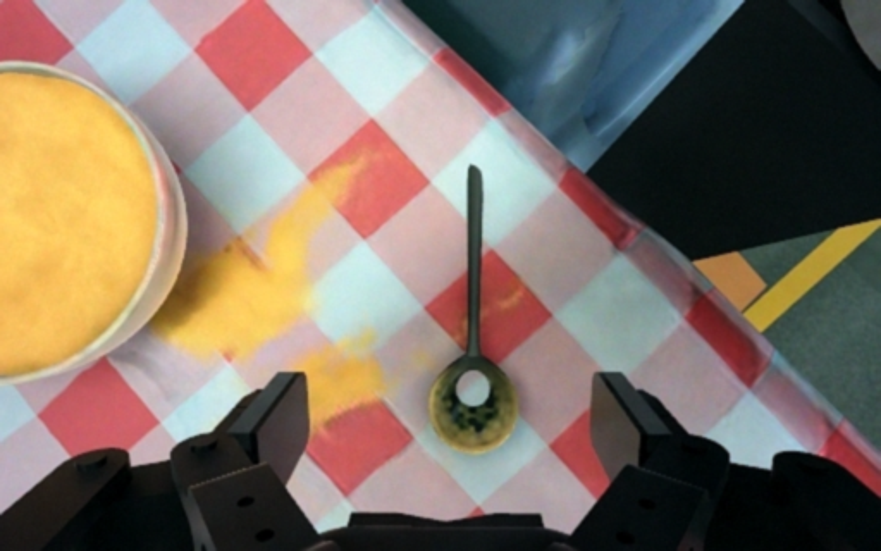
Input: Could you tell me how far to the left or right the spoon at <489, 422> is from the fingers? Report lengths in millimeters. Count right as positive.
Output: 17
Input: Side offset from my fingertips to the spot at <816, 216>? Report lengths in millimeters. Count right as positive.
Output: 234
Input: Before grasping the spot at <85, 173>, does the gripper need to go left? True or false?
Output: True
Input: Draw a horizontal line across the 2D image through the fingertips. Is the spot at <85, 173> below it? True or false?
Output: False
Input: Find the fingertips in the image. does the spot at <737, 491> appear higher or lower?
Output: Lower
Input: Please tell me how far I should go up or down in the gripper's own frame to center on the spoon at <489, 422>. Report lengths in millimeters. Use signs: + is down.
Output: 43
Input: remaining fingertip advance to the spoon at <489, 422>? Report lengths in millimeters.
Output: 68
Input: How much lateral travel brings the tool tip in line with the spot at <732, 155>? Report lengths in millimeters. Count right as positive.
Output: 191
